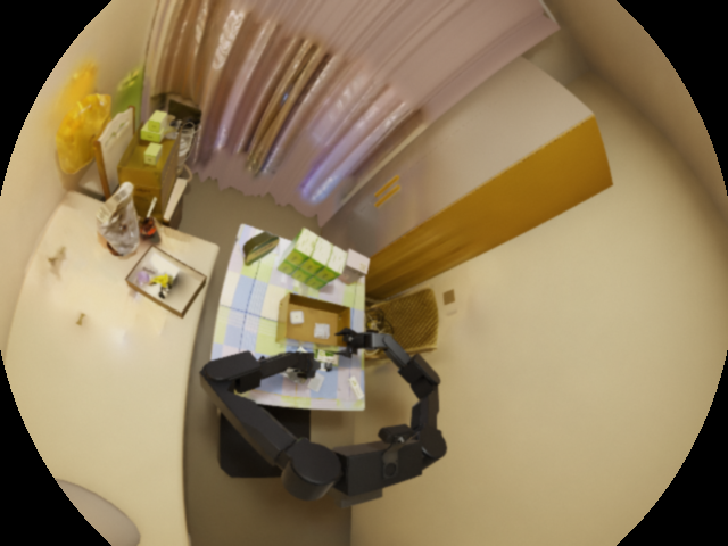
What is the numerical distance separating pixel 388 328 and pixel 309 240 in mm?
999

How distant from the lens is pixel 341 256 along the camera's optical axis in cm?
120.9

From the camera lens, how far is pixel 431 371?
1021 millimetres

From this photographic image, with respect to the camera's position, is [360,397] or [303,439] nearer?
[303,439]

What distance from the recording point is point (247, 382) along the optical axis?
2.139 feet

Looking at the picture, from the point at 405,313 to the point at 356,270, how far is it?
2.033 feet

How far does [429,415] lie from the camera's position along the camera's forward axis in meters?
0.791

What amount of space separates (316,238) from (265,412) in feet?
2.601

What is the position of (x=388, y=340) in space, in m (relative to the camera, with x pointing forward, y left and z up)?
(1.045, -0.102, -0.283)

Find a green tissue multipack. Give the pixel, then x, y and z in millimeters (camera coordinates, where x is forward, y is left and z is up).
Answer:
[323,265], at (1134, 180, 33)

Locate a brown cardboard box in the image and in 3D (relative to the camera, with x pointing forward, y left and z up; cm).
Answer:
[315,309], at (130.8, 25.1, -19.2)

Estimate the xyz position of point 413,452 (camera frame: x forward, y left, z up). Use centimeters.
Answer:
(59.4, -14.0, -50.8)

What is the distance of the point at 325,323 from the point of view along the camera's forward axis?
131.2cm

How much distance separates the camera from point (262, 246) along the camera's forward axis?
1136 millimetres

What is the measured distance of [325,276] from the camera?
1.208 m

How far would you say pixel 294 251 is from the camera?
3.564ft

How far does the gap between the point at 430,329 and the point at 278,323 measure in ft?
3.095

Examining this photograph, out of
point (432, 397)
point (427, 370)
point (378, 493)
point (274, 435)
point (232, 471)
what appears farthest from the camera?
point (232, 471)

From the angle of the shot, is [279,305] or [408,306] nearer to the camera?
[279,305]
